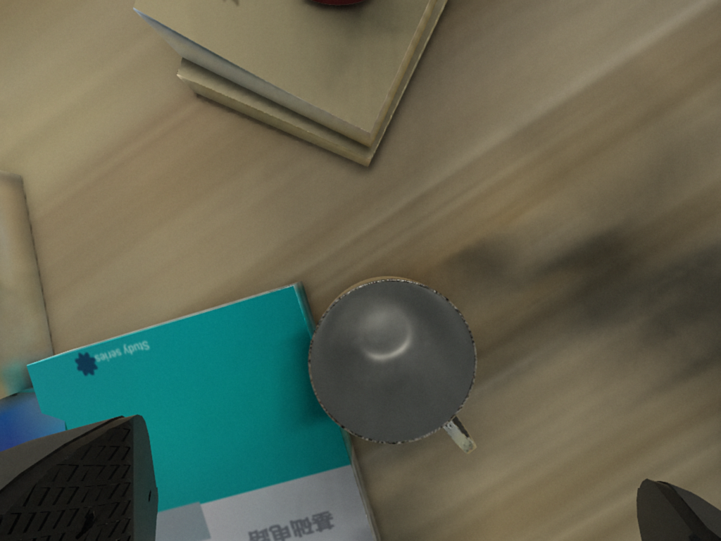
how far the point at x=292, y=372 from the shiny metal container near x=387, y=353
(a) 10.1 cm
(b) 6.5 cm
b
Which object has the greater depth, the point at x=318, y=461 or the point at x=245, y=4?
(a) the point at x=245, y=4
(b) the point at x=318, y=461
b
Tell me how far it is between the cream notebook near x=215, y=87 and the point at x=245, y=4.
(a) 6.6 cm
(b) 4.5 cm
b
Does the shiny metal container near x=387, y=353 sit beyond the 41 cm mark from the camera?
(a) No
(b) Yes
a
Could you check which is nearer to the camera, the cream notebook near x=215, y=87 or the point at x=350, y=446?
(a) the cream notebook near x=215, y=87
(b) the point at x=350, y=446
a
